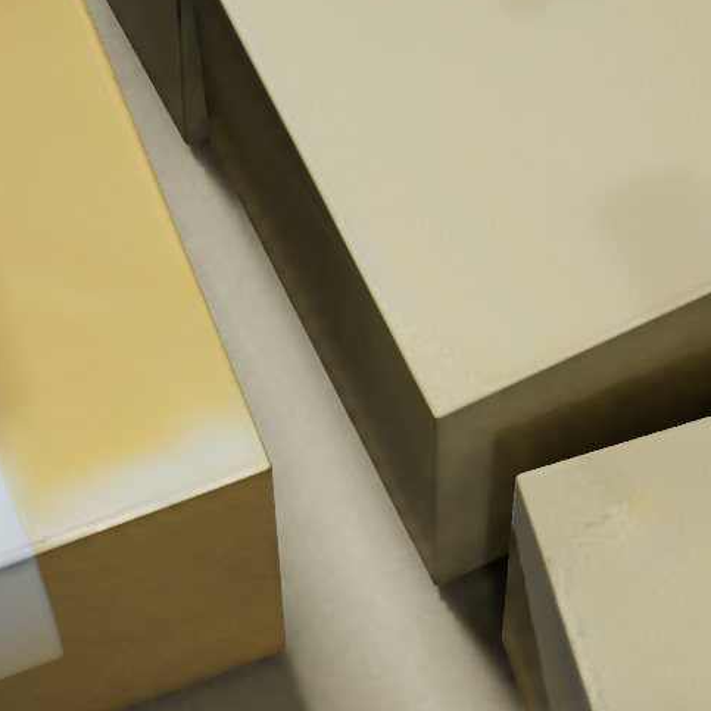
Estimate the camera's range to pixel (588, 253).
5.1 feet
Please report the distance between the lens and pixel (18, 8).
5.1 feet
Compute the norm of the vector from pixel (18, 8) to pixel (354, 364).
0.8 feet
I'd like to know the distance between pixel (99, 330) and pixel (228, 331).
1.0 feet
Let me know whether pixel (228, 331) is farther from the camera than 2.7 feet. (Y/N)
Y
